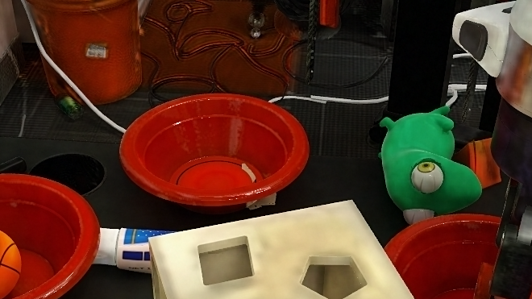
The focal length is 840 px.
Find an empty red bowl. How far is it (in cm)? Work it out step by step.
Pixel: (247, 130)
Endpoints: (119, 153), (308, 153)
Span in pixels = 308 − 119 = 189 px
True span ≈ 17.2 cm
Depth = focal length × true span / span in pixels = 840 × 17.2 / 189 = 76.4 cm
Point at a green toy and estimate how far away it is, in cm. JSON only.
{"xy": [430, 189], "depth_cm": 73.7}
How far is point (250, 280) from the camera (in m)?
0.507
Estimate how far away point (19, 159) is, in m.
0.802
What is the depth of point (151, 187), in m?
0.721
